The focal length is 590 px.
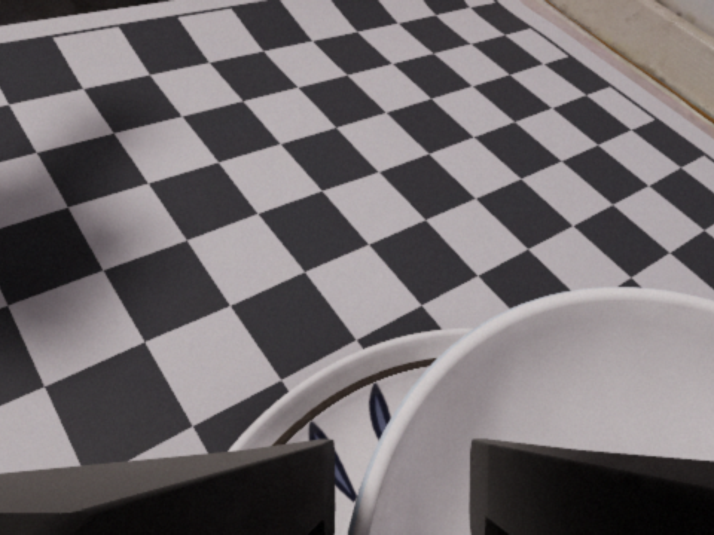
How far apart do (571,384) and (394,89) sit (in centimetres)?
31.3

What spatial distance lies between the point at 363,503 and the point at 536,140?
0.349 metres

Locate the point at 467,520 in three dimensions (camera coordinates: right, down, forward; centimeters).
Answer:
(2.4, 5.6, 13.0)

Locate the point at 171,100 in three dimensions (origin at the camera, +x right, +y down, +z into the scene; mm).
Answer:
(-110, -100, 362)

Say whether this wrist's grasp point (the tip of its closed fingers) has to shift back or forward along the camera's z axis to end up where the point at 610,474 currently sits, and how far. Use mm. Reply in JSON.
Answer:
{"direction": "back", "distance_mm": 56}

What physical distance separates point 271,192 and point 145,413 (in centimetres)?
13.7

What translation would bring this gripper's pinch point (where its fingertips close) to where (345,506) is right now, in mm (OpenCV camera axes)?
(-11, 42, 93)

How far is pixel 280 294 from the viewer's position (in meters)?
0.282

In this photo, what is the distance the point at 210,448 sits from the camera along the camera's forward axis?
0.231 metres

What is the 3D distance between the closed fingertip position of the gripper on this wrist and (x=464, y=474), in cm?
3.6

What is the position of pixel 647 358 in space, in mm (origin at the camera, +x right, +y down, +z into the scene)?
(63, 20, 125)

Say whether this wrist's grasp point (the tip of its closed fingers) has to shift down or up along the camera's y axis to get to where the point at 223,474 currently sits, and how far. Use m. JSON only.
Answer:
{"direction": "up", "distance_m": 0.021}

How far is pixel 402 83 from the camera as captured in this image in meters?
0.411

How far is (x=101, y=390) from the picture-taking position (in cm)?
24.0

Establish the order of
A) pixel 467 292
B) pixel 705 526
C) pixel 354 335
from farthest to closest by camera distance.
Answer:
pixel 467 292
pixel 354 335
pixel 705 526

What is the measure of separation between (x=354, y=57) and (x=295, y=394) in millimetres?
298

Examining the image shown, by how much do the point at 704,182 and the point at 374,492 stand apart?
15.48 inches

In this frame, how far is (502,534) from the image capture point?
0.263 feet

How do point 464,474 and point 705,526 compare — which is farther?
point 464,474

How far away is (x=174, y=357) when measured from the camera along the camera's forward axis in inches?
10.00

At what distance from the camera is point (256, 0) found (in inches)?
17.23

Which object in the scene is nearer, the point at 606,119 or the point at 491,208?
the point at 491,208

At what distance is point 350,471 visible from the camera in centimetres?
19.3

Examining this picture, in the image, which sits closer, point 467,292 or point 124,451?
point 124,451

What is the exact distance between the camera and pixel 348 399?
19.1 centimetres

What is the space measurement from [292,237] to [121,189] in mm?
91

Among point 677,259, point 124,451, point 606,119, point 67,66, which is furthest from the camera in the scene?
point 606,119
